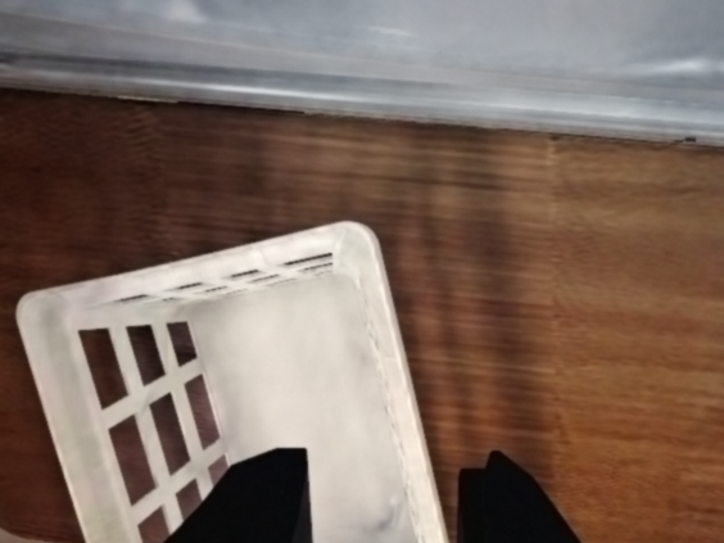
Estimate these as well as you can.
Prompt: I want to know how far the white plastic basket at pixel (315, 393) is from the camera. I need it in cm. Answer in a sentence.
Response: The white plastic basket at pixel (315, 393) appears at a camera distance of 25.7 centimeters.

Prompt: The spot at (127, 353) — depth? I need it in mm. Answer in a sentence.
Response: The spot at (127, 353) is at a depth of 228 millimeters.

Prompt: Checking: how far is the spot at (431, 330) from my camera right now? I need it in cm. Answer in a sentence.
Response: The distance between the lens and the spot at (431, 330) is 24.9 centimeters.

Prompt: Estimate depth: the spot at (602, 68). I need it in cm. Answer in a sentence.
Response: The distance between the lens and the spot at (602, 68) is 14.9 centimeters.

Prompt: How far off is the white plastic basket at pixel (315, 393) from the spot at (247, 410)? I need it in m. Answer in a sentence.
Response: A string stretched from the spot at (247, 410) to the white plastic basket at pixel (315, 393) would measure 0.026 meters.

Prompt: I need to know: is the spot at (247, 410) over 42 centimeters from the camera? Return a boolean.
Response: false

